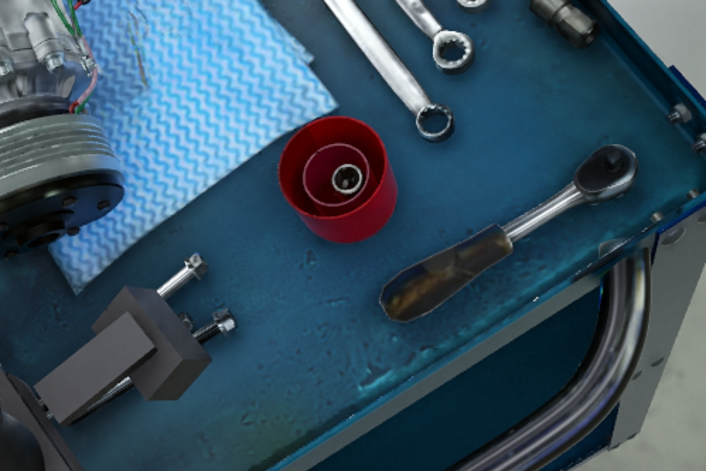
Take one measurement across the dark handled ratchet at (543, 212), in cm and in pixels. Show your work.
Physical size: about 14.2 cm
Edge pixels: (386, 312), (634, 156)
Apparent size = sqrt((634 - 386)^2 + (312 - 156)^2) = 293 px
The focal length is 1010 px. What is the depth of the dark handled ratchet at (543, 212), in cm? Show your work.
Depth = focal length * physical size / apparent size = 1010 * 14.2 / 293 = 48.9 cm
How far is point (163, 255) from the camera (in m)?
0.570
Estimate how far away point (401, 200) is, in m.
0.539
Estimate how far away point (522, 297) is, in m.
0.505
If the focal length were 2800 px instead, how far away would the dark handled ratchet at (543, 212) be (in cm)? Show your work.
Depth = focal length * physical size / apparent size = 2800 * 14.2 / 293 = 135.7 cm
